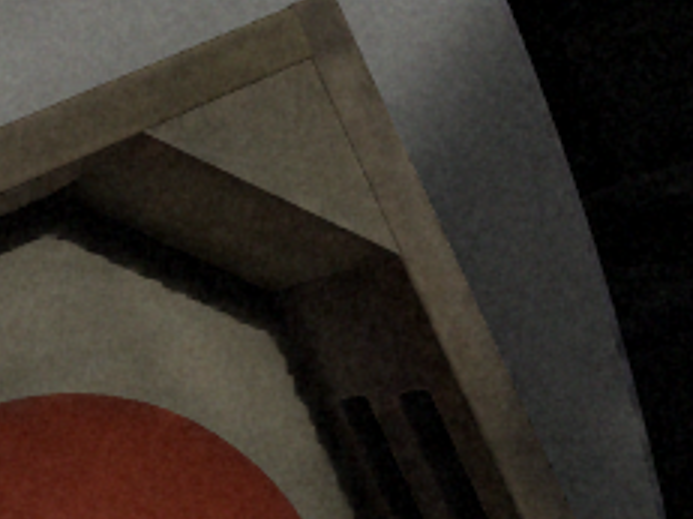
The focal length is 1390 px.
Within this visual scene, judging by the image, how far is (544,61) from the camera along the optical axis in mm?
1068

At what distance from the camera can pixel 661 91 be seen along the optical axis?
127.7 cm

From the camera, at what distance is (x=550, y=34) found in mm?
933

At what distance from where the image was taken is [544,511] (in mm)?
220

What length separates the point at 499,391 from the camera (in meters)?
0.22

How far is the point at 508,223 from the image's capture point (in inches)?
11.35

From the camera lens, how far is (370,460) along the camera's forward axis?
0.830 ft

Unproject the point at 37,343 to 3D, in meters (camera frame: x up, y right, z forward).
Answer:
(-0.014, -0.053, 0.235)

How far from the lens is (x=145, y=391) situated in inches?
9.55

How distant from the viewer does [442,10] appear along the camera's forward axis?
288mm
